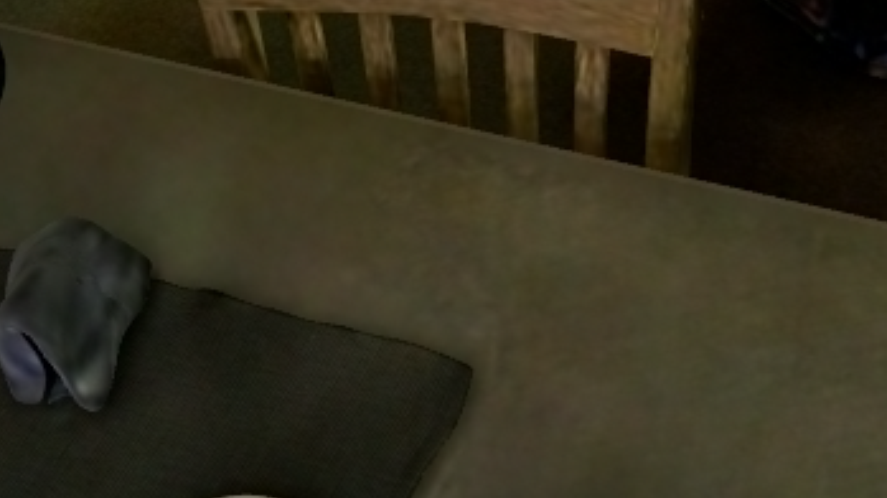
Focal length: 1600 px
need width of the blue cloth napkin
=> 0.08m
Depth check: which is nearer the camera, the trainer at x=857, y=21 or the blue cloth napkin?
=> the blue cloth napkin
